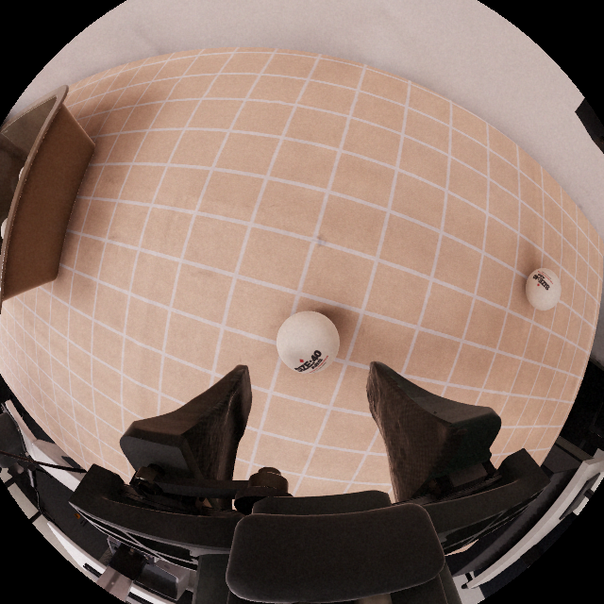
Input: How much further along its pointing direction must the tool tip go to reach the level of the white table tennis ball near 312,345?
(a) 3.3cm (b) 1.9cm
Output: (b) 1.9cm
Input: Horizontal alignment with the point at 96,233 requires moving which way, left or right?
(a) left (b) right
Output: (a) left
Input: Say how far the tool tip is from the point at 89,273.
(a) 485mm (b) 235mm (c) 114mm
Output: (b) 235mm
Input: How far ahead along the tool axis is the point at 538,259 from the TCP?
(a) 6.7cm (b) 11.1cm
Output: (a) 6.7cm
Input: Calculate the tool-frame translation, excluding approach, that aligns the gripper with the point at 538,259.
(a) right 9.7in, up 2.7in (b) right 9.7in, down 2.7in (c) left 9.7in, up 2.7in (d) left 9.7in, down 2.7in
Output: (a) right 9.7in, up 2.7in
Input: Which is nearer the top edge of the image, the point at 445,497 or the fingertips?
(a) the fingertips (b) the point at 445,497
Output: (a) the fingertips
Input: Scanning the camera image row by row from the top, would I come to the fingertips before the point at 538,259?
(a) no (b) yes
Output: (a) no
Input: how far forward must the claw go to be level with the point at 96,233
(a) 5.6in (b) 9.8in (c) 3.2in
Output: (c) 3.2in
